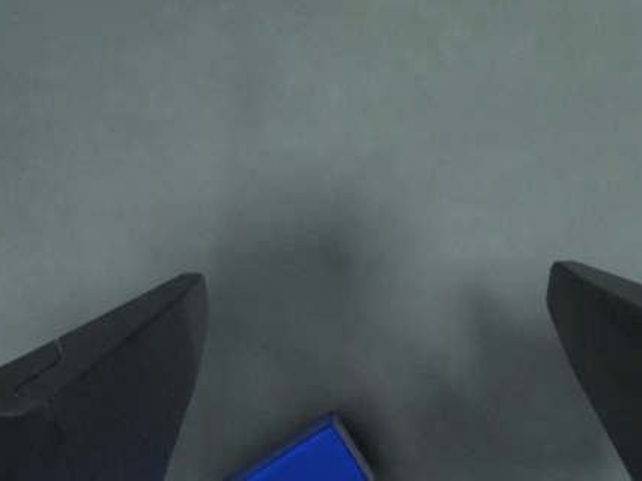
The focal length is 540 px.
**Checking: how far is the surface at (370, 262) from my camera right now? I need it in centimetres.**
around 17.7cm

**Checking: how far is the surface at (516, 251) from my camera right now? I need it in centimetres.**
around 17.6cm

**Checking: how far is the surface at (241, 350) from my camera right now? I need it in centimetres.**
around 17.8cm

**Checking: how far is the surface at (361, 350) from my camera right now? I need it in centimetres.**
around 17.7cm

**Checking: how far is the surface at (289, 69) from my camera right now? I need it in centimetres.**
around 17.8cm

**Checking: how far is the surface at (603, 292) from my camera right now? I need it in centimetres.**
around 8.7cm

